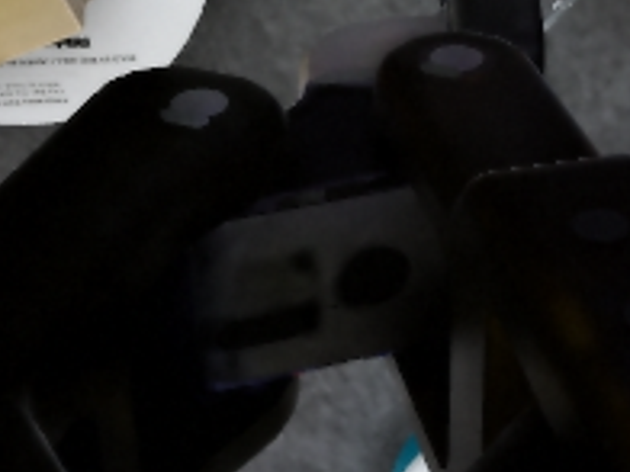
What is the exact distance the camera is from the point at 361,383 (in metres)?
0.490

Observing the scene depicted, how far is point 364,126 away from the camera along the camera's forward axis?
128 mm

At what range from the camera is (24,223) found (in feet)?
0.356

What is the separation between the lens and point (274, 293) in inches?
4.88

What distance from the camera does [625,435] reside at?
0.273 ft

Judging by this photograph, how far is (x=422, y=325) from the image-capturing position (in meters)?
0.130

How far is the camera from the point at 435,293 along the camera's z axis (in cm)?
12.8

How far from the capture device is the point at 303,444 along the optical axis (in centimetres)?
50.4
